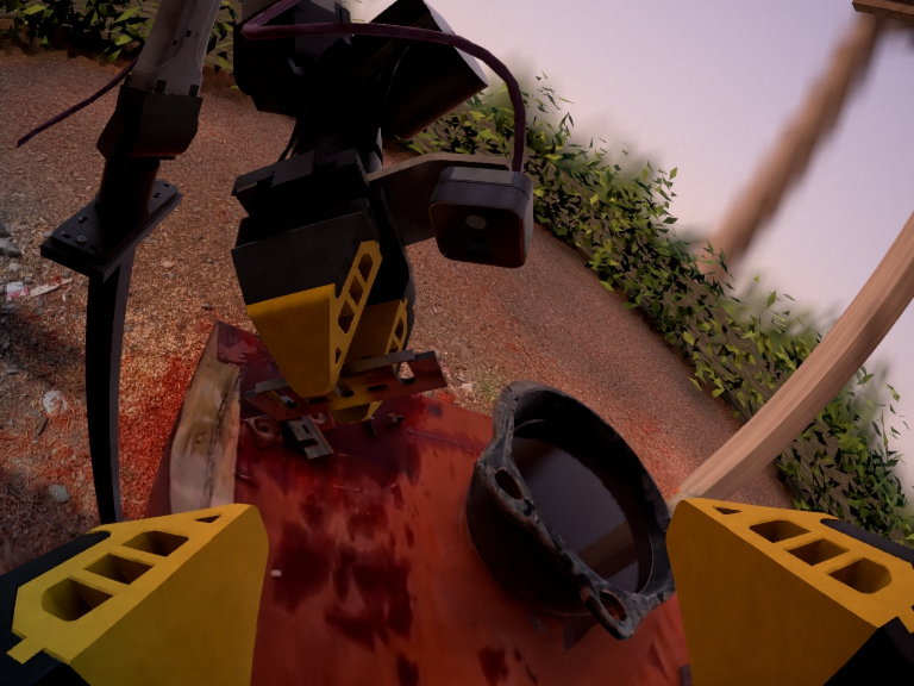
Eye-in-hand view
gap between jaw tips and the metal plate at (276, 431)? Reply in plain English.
Measured at the fingertips, my distance to the metal plate at (276, 431) is 27.7 centimetres.
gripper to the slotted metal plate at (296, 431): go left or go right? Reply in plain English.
In the photo, the slotted metal plate at (296, 431) is found to the left of the gripper.
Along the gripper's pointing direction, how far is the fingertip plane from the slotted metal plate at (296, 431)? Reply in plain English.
Depth-wise, along the approach, the slotted metal plate at (296, 431) lies in front of the fingers by 21.0 centimetres.
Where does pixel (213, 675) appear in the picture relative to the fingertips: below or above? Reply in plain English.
Pixel (213, 675) appears below the fingertips in the picture.
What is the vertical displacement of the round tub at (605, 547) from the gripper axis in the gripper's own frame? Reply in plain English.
Measured in the wrist cam image, the round tub's vertical distance from the end effector's aim line is 22.6 centimetres down.
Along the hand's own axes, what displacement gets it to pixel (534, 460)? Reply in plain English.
The hand-frame displacement from the fingertips to pixel (534, 460) is 7.3 centimetres right, 17.5 centimetres down and 25.2 centimetres forward.
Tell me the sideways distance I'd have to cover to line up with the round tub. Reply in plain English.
The side offset from the fingertips to the round tub works out to 13.1 centimetres right.
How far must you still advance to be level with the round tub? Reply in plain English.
Measured along the approach axis, the fingertips are short of the round tub by 18.3 centimetres.
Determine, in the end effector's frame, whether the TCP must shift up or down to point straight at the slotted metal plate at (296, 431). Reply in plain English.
For pointing at the slotted metal plate at (296, 431), the required vertical shift in the end effector's frame is down.
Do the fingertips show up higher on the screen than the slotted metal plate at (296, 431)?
No.
